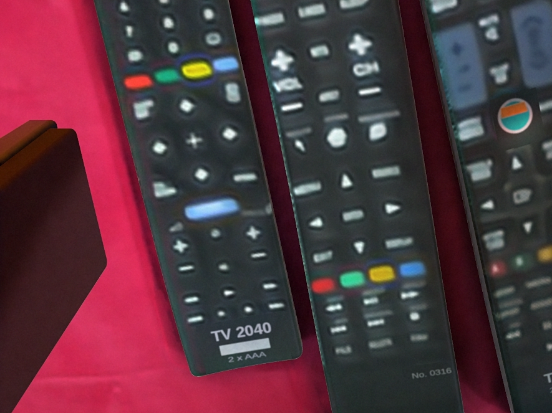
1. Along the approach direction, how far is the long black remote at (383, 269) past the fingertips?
0.093 m
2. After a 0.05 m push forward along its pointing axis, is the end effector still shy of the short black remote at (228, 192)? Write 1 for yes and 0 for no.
1
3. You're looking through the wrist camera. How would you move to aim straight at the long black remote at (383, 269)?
Right: 0.016 m; down: 0.072 m
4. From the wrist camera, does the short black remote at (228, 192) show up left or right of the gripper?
Left
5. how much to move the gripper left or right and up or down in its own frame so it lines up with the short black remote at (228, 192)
Left: 0.037 m; down: 0.049 m
